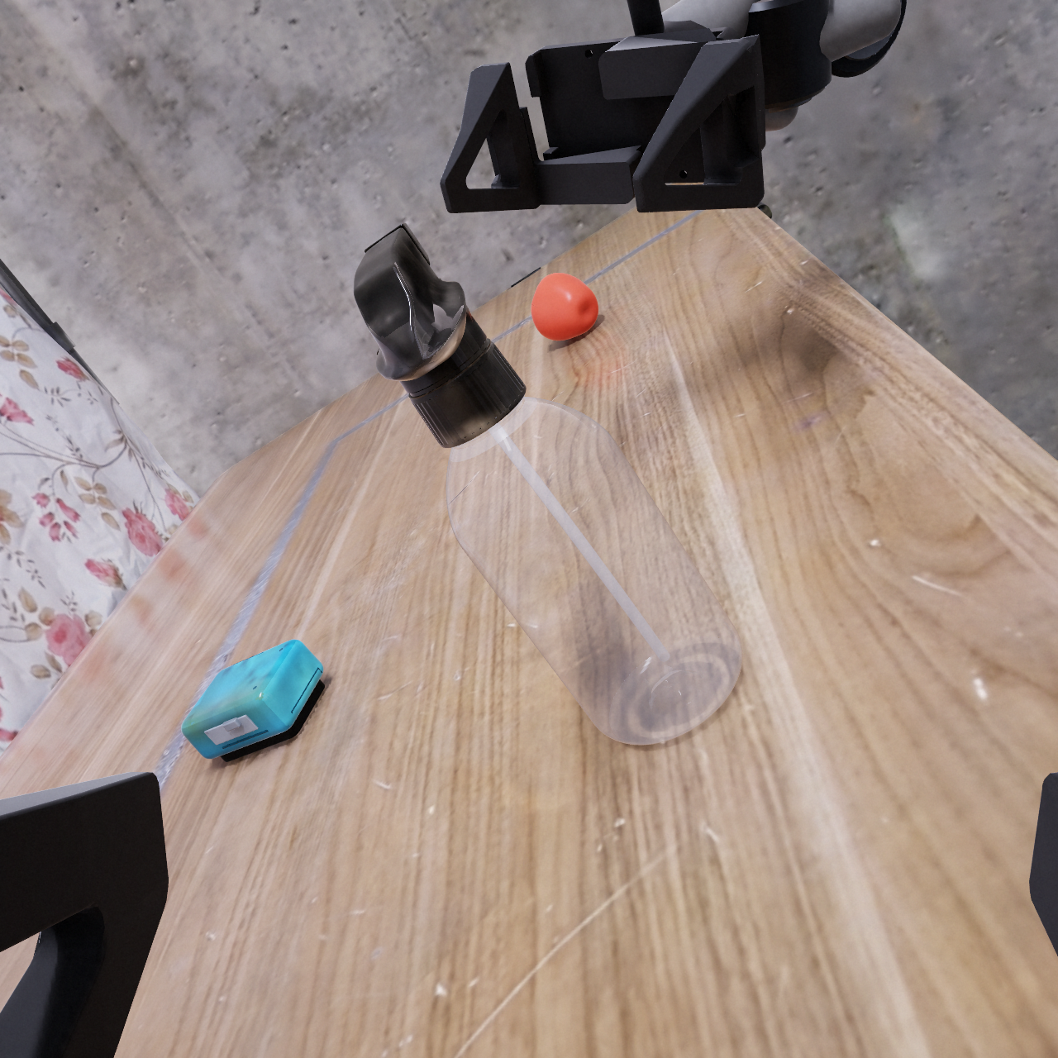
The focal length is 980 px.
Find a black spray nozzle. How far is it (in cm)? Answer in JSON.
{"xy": [438, 383], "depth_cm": 28.7}
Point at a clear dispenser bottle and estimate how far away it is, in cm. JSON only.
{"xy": [658, 674], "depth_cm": 31.2}
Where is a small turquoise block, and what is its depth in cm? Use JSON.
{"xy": [266, 698], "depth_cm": 49.4}
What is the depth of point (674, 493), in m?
0.483
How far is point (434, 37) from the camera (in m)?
1.105
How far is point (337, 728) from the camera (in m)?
0.487
